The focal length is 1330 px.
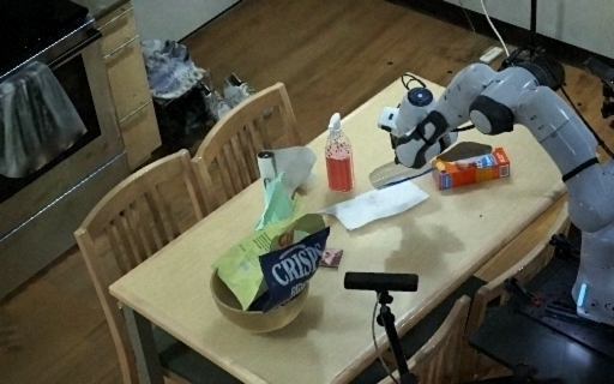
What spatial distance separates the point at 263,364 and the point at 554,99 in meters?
1.01

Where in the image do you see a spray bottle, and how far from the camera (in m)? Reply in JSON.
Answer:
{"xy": [335, 167], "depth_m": 3.898}

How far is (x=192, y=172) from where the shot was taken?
4047 mm

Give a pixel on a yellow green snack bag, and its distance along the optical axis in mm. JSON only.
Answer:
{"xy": [244, 264], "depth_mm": 3548}

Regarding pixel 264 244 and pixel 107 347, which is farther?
pixel 107 347

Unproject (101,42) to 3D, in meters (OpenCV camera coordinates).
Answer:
(-0.754, -0.548, 4.886)

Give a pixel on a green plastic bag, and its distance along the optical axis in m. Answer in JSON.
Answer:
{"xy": [282, 211], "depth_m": 3.619}

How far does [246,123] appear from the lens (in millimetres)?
4179

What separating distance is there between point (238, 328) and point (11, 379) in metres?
1.33

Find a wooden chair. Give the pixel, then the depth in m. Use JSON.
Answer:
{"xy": [112, 201], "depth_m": 3.870}

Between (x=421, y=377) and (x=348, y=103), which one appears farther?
(x=348, y=103)

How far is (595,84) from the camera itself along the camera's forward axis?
555.8cm

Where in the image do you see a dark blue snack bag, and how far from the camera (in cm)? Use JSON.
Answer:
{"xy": [300, 264], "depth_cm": 337.4}

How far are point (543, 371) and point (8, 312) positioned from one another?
230.0 centimetres

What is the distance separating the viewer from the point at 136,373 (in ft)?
13.38

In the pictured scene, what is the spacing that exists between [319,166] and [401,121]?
51.2 cm

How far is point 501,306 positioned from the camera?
11.152 ft

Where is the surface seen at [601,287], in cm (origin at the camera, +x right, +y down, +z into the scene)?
(71.5, 23.2, 323.7)

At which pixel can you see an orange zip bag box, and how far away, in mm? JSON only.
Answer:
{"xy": [446, 174], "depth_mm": 3885}

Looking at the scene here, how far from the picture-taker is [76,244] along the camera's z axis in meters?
5.08

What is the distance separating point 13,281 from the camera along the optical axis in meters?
4.83

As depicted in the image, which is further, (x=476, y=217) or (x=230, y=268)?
(x=476, y=217)

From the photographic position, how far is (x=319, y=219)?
3551 mm
